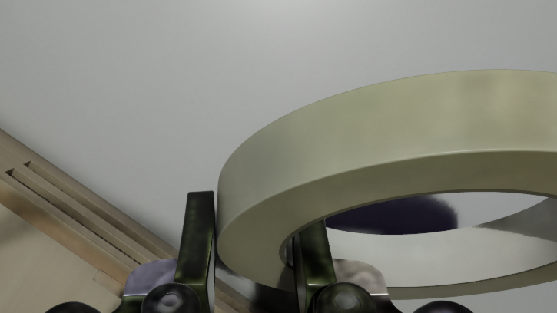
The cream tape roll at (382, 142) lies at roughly 10.8cm from the camera.
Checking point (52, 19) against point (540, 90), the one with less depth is point (540, 90).
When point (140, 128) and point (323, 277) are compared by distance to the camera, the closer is point (323, 277).
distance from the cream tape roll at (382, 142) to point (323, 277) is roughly 3.6cm
